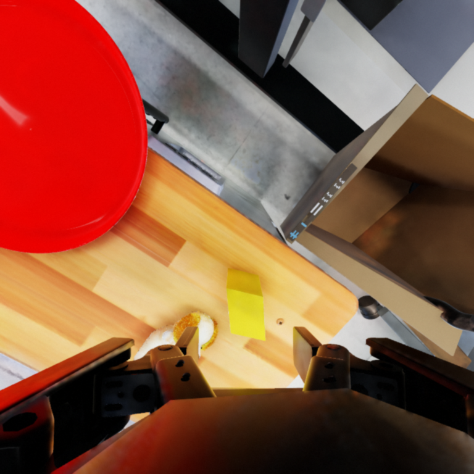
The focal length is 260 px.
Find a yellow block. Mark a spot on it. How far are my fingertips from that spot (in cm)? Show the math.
Where the fingertips would meet: at (245, 341), depth ≈ 15.5 cm
Yellow block: at (250, 323), depth ≈ 20.1 cm
Forward = object depth − fingertip depth = 20.1 − 15.5 = 4.6 cm
Right of the fingertips ≈ 0.5 cm
Down from the fingertips ≈ 0.5 cm
Distance = √(forward² + right² + down²) = √(4.6² + 0.5² + 0.5²) = 4.7 cm
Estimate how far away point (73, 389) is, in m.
0.079
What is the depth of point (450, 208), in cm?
61.5
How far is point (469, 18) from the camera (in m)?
0.662
